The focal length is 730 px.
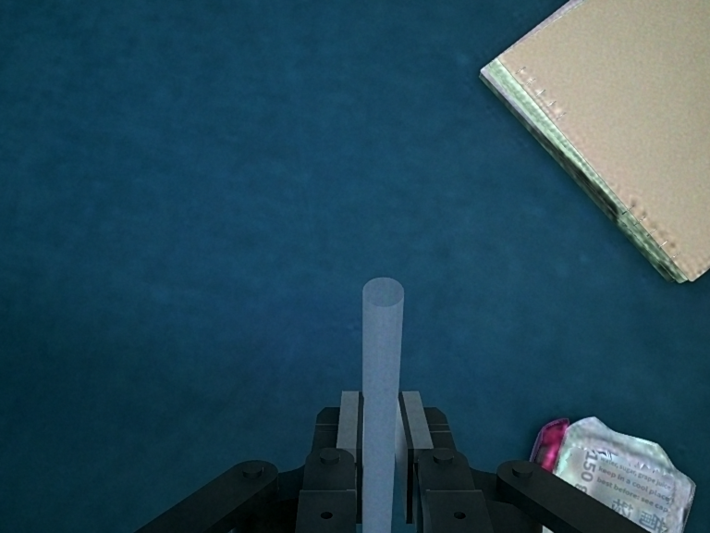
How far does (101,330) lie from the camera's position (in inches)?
18.88

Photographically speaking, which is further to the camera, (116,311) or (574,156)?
(574,156)

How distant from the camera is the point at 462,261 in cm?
51.0

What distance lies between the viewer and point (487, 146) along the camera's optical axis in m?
0.537

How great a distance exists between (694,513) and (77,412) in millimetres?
402

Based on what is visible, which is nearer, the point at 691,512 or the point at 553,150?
the point at 691,512

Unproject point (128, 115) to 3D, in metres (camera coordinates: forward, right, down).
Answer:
(0.524, -0.163, -0.108)

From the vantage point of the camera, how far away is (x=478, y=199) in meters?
0.524

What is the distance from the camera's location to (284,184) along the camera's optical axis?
1.698 ft

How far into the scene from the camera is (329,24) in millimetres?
557

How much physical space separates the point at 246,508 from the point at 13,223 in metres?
0.402

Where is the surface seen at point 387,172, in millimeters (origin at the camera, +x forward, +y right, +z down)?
(526, 24, -68)

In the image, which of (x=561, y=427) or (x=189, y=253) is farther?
(x=189, y=253)

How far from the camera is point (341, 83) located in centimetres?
54.3

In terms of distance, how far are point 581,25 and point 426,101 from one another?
5.12 inches

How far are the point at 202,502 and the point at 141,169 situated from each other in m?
0.390

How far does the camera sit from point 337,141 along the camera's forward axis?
1.738 feet
